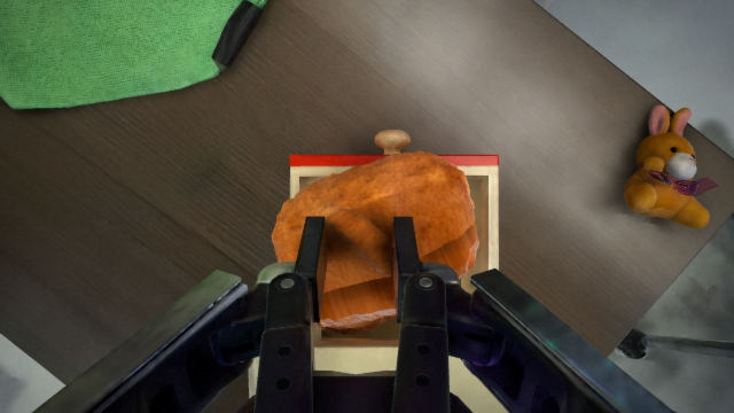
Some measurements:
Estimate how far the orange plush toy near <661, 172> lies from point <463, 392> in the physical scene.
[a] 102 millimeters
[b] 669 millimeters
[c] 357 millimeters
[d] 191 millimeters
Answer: d
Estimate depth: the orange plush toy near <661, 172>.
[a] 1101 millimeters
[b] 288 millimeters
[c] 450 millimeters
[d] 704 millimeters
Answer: b
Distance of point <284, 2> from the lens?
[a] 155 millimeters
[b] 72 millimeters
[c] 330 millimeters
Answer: c
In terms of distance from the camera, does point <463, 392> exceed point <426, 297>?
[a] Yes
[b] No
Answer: a
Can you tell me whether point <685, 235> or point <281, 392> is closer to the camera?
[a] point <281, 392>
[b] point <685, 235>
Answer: a
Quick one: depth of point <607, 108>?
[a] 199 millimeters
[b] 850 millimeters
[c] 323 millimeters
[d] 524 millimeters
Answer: c
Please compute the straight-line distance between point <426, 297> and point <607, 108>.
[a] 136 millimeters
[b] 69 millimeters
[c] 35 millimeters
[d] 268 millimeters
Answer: d
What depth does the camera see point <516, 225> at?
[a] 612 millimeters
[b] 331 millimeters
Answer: b
